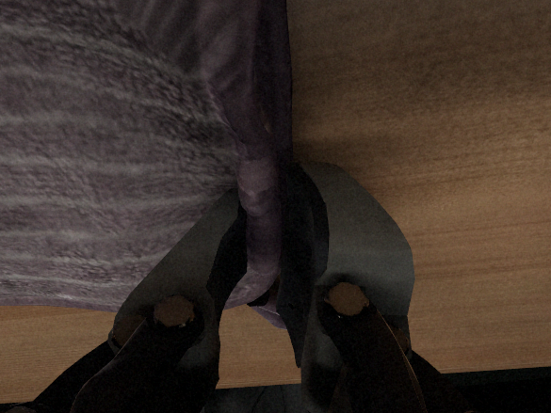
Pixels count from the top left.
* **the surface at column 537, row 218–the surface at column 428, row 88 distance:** 68 mm
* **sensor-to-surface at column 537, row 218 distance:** 145 mm
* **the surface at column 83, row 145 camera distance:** 108 mm
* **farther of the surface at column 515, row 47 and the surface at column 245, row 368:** the surface at column 245, row 368
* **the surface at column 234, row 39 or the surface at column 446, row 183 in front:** the surface at column 234, row 39
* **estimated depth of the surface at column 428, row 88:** 111 mm
